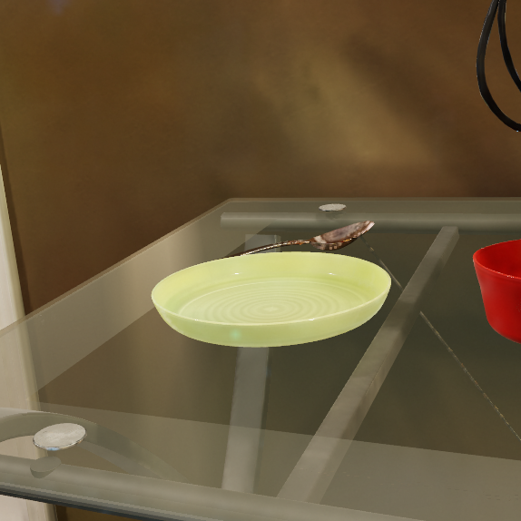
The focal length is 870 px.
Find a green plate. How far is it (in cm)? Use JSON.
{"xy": [262, 297], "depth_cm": 72.7}
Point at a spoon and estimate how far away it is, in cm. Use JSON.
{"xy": [335, 242], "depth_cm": 86.7}
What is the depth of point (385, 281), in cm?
68.3
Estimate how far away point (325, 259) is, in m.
0.76
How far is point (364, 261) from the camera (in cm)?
72.5
